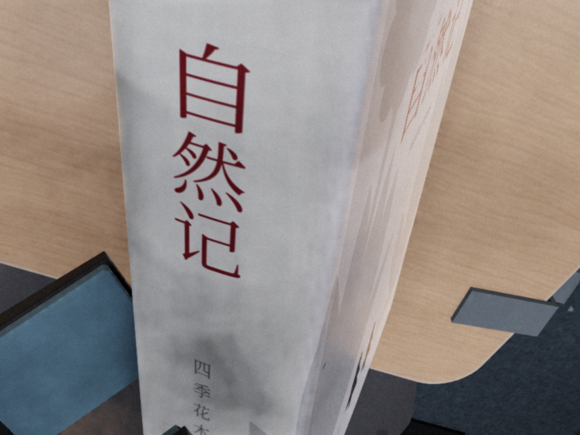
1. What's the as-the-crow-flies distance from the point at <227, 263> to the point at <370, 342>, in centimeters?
roughly 13.5 centimeters
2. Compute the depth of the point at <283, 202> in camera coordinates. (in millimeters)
Roughly 92 millimeters from the viewpoint.
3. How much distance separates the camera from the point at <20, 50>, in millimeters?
The point at <20, 50> sits about 229 millimeters away.
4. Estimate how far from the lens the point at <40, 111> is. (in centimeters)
It's about 24.4 centimeters away.
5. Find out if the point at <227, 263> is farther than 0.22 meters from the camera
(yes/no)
No.
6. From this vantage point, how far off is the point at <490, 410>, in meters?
Depth: 1.389 meters.
